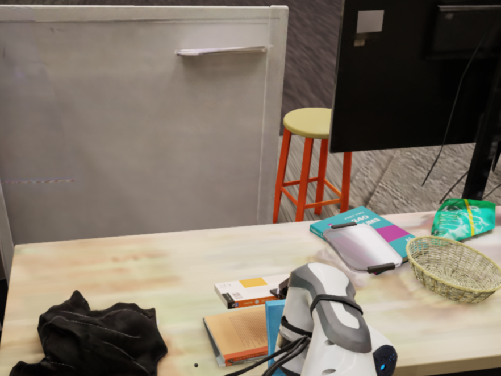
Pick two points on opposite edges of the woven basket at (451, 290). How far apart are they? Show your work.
Physical size ≈ 22.5 cm
Edge pixels: (405, 248), (498, 289)
Apparent size = √((498 − 405)² + (289 − 248)²) = 102 px
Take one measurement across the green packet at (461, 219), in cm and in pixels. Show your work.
Physical size ≈ 15.6 cm
Edge pixels: (434, 217), (495, 222)
Apparent size = √((495 − 434)² + (222 − 217)²) = 61 px
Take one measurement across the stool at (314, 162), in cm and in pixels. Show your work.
Physical size ≈ 51.8 cm
Edge pixels: (311, 208), (318, 107)
Apparent size = √((318 − 311)² + (208 − 107)²) = 101 px
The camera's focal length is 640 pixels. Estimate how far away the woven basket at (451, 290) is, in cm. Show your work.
Depth = focal length × physical size ÷ apparent size = 640 × 22.5 ÷ 102 = 141.2 cm
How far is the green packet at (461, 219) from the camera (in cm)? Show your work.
Depth = focal length × physical size ÷ apparent size = 640 × 15.6 ÷ 61 = 163.7 cm
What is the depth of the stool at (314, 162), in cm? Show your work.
Depth = focal length × physical size ÷ apparent size = 640 × 51.8 ÷ 101 = 328.2 cm
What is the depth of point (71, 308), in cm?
138.2
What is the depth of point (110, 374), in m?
1.25
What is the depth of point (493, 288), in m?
1.41
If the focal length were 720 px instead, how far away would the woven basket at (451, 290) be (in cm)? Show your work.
Depth = focal length × physical size ÷ apparent size = 720 × 22.5 ÷ 102 = 158.8 cm
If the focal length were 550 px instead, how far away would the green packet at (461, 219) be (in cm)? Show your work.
Depth = focal length × physical size ÷ apparent size = 550 × 15.6 ÷ 61 = 140.7 cm
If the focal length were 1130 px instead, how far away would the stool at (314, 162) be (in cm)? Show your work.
Depth = focal length × physical size ÷ apparent size = 1130 × 51.8 ÷ 101 = 579.5 cm
